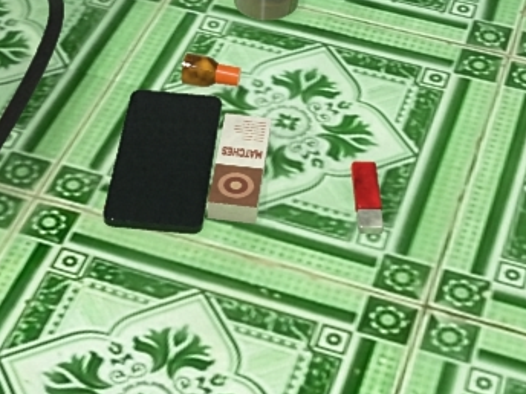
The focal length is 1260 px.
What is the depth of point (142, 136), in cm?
141.4
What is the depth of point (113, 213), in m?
1.332
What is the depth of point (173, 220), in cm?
132.5
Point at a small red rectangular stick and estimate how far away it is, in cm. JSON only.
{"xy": [373, 220], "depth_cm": 132.7}
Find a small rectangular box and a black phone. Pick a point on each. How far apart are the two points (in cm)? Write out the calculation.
Small rectangular box: pixel (230, 173), depth ~ 135.9 cm
Black phone: pixel (146, 168), depth ~ 137.9 cm
Offset in the image plane ~ 9.1 cm
Depth offset = 137.9 - 135.9 = 2.0 cm
Distance = sqrt(offset in the image plane**2 + depth offset**2) = sqrt(9.1**2 + 2.0**2) = 9.3 cm
